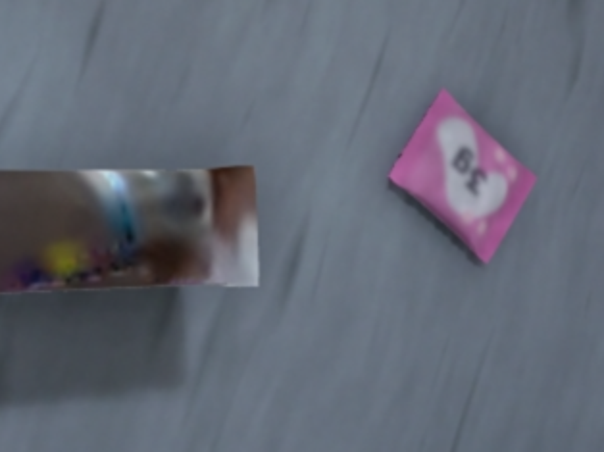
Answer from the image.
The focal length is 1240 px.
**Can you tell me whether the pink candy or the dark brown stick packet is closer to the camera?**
The dark brown stick packet is in front.

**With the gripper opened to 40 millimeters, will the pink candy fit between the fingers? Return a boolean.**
True

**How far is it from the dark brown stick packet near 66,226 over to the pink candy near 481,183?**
~118 millimeters

